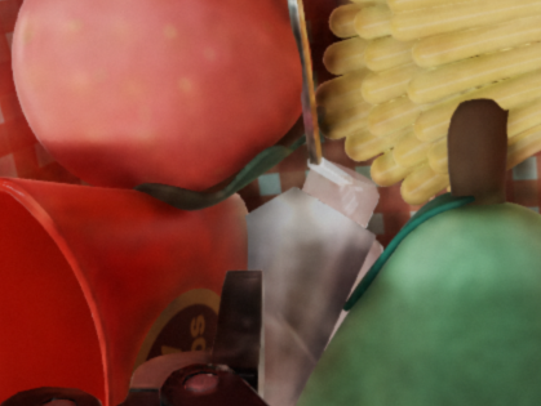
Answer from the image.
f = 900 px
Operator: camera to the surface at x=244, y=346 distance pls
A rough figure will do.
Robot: Approx. 0.13 meters
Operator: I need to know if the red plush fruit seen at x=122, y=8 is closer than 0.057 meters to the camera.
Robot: No
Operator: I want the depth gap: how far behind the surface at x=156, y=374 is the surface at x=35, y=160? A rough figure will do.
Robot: Approx. 0.04 meters
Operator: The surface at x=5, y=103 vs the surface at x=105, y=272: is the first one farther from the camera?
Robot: Yes
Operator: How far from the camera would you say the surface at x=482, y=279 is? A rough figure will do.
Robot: Approx. 0.15 meters
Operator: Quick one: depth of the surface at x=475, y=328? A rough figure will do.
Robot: Approx. 0.15 meters
